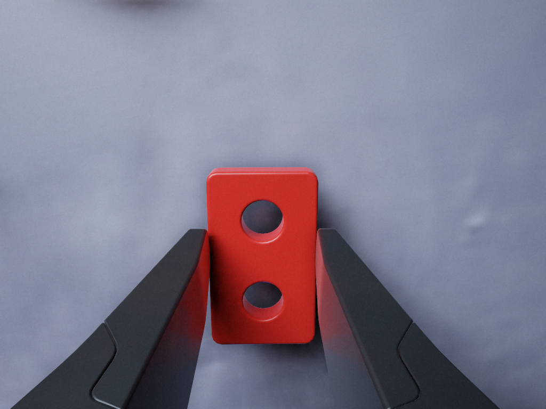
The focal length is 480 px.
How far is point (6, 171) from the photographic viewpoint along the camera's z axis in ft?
0.41

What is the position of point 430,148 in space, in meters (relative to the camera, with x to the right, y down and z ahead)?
(0.040, -0.014, 0.124)

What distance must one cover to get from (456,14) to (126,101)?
0.08 meters

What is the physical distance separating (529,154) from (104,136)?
0.11 metres

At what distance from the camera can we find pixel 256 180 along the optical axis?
0.11m

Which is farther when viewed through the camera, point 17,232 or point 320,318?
point 17,232

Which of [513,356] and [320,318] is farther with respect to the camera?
[513,356]

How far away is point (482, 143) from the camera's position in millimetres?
124

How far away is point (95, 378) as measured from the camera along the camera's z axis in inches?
2.68

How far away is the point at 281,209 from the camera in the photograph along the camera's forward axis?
0.363ft

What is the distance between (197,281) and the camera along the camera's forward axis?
0.10 meters

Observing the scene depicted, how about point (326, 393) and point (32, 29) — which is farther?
point (326, 393)

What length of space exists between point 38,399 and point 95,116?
76 mm

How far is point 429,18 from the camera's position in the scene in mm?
116

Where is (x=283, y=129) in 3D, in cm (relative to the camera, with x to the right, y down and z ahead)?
(0.3, -1.9, 12.3)

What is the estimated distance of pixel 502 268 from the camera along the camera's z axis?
0.433 ft
